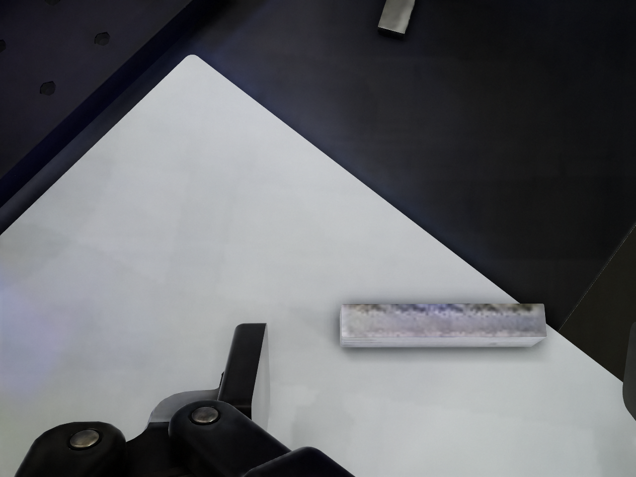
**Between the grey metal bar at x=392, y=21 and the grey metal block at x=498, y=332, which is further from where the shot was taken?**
The grey metal bar.

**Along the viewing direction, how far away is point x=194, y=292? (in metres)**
Approx. 0.215 m.

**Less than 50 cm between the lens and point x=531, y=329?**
Yes.

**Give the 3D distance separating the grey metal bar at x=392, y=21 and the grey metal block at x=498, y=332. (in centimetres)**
Approx. 12.0 cm.

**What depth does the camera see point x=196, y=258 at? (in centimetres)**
Approx. 21.9 cm.

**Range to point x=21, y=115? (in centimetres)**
Approx. 22.8 cm.

